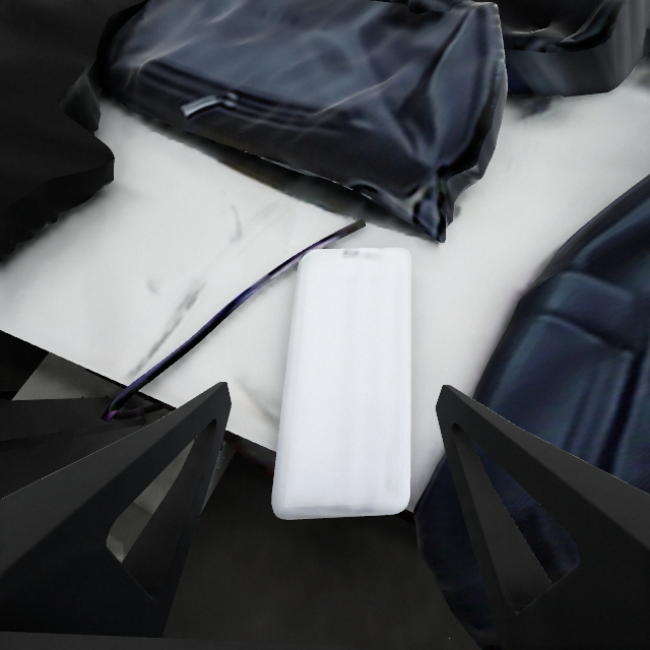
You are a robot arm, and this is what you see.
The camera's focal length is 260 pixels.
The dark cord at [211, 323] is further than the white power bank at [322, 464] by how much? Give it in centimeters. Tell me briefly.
Estimated 3.6 cm.
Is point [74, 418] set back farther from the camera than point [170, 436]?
yep
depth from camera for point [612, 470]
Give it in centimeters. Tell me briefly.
It's roughly 12.4 cm from the lens.
